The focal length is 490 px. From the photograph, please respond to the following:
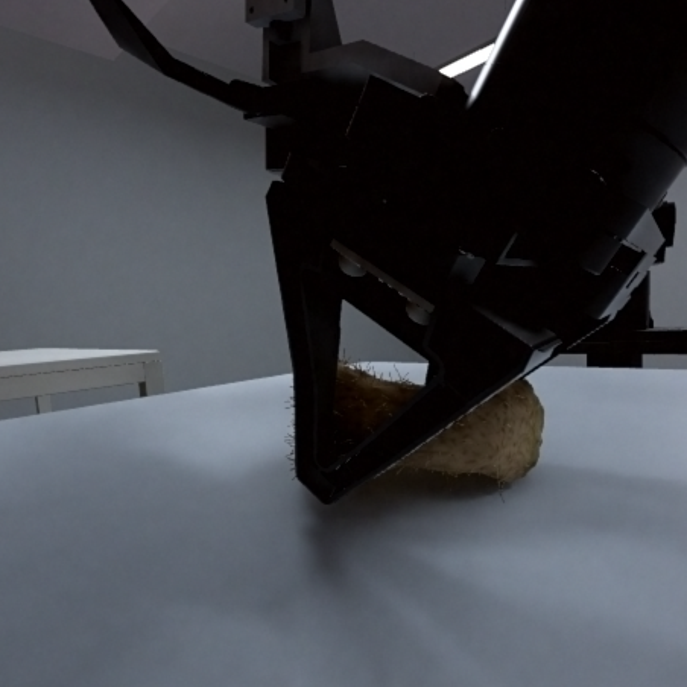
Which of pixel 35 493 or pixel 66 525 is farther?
pixel 35 493

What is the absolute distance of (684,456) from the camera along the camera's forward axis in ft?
0.564

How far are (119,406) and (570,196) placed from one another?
0.362 meters

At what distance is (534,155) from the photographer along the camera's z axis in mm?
91

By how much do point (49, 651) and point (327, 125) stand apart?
0.155 m

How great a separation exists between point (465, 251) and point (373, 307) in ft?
0.106

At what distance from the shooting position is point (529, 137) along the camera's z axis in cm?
11.3

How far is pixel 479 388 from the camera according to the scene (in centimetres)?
10.3

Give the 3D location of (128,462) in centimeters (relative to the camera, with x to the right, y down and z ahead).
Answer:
(-9.4, 5.2, 21.1)

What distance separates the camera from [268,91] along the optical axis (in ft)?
0.494

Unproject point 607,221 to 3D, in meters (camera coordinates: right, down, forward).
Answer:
(0.046, -0.021, 0.086)

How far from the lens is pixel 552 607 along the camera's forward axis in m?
0.089

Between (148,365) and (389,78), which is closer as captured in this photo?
(389,78)

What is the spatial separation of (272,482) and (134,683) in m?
0.096

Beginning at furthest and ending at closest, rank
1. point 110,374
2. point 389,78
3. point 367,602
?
point 110,374 → point 389,78 → point 367,602

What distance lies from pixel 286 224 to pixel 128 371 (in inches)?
48.04

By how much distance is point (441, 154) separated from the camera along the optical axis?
101mm

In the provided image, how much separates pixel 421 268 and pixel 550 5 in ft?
0.223

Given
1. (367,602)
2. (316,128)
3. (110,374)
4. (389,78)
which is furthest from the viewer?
(110,374)

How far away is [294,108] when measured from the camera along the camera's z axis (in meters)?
0.153

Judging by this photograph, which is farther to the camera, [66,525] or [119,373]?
[119,373]

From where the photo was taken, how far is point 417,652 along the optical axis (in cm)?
7.9

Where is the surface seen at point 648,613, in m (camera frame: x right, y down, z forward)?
(0.056, 0.049, 0.086)
